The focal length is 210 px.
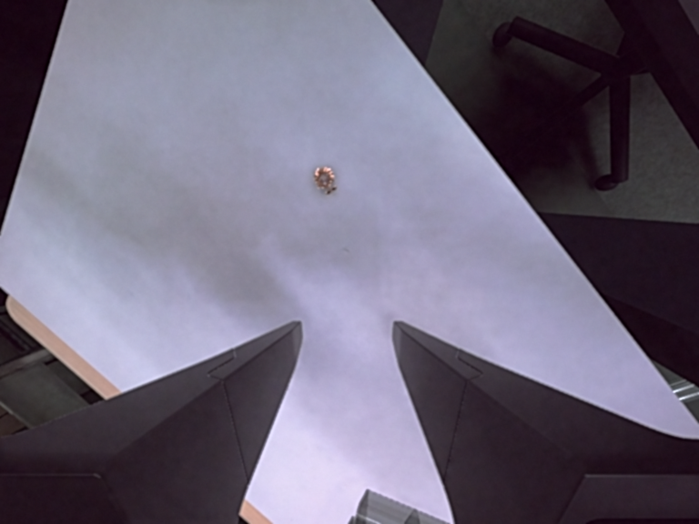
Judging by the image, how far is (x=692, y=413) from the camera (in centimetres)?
78.2

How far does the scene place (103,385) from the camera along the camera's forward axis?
322 mm

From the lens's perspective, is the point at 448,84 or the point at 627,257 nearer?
the point at 627,257

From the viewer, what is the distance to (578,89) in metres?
0.576

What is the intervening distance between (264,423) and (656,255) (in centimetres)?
49.1

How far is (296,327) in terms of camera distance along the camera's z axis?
8.8 cm

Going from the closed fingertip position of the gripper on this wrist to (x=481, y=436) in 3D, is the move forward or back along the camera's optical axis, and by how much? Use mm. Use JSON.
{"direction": "back", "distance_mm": 58}

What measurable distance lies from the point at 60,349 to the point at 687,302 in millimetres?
815

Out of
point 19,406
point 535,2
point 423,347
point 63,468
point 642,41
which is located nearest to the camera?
point 63,468

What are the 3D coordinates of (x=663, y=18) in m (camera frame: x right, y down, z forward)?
(0.368, -0.285, 0.241)

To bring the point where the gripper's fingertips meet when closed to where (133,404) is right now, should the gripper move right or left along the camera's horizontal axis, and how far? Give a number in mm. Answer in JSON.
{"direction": "left", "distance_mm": 38}

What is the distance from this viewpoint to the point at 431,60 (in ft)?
2.005

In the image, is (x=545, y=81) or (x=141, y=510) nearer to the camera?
(x=141, y=510)

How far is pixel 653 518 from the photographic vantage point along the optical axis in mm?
27

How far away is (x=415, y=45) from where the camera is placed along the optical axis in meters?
0.399

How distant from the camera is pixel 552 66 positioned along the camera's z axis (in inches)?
22.48

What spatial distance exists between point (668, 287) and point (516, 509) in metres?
0.405

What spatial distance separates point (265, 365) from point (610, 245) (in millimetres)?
528

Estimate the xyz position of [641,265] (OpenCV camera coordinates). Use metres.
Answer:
(0.397, 0.004, 0.280)

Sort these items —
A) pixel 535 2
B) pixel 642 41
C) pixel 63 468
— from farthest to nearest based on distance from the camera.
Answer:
pixel 535 2 > pixel 642 41 > pixel 63 468

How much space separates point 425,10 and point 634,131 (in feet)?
2.388

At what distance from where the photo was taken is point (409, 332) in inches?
3.11

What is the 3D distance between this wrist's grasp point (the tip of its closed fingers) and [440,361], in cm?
5.1

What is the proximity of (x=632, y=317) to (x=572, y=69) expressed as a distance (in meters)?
0.714

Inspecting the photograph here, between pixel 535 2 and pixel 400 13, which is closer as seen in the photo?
pixel 400 13

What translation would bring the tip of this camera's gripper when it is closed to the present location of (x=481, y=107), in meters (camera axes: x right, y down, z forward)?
(0.402, -0.499, 0.524)

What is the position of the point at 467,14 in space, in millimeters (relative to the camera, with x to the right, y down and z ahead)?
(326, -686, 569)
